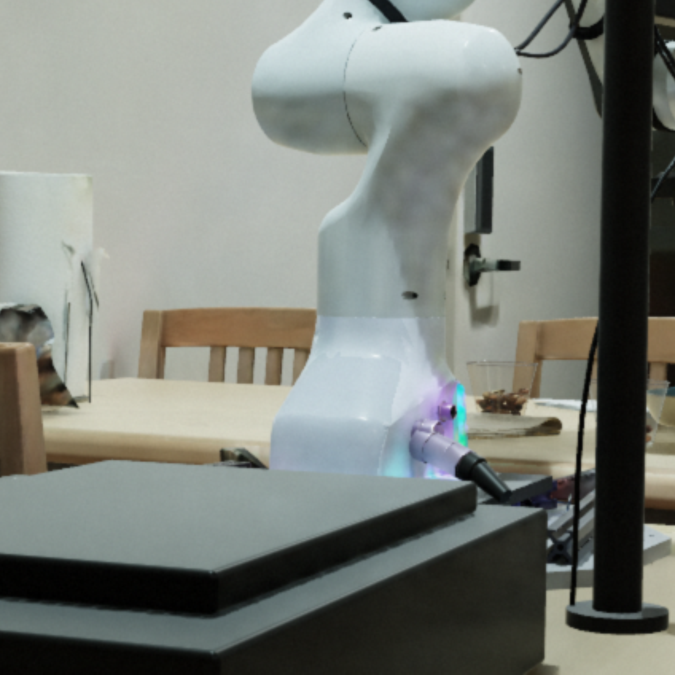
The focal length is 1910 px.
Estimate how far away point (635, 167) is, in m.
1.202
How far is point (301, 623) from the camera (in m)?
0.760
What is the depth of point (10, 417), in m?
1.866
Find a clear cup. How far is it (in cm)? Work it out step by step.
Position in the image: (508, 386)
Opposite edges: (471, 388), (531, 388)
Size in pixels = 531 - 471 = 60 px
Physical size ≈ 7.2 cm
Distance = focal length * physical size / size in pixels = 1910 * 7.2 / 60 = 229.2 cm
